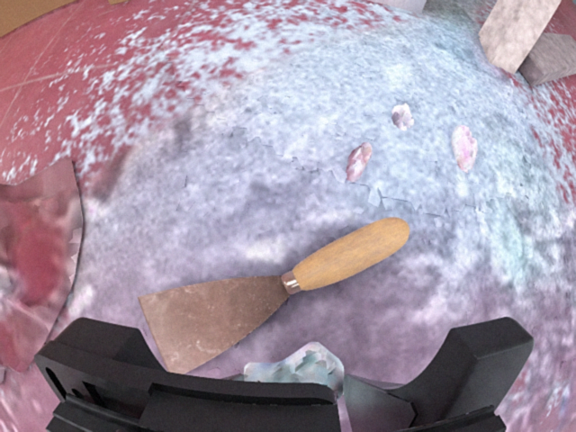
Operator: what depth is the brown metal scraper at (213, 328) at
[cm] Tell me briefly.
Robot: Roughly 19.2 centimeters.
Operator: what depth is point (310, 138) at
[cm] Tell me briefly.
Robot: Roughly 23.2 centimeters.
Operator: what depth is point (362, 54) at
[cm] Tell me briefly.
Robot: Roughly 25.9 centimeters.
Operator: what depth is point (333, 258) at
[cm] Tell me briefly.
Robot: Roughly 18.8 centimeters.
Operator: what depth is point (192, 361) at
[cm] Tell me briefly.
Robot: Roughly 18.7 centimeters.
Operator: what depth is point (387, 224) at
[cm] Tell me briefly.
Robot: Roughly 19.3 centimeters.
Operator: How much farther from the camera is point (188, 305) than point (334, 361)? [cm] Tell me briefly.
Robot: About 5.8 centimeters.
